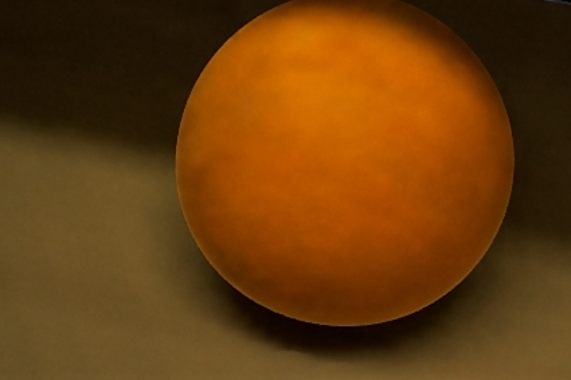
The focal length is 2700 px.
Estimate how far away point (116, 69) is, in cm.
39.3
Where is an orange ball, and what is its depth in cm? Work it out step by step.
Location: (315, 214)
Edges: (176, 159), (514, 159)
Apparent size = 514 - 176 = 338 px
Physical size: about 4.1 cm
Depth = focal length * physical size / apparent size = 2700 * 4.1 / 338 = 32.8 cm
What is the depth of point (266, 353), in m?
0.337
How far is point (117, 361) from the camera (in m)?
0.336
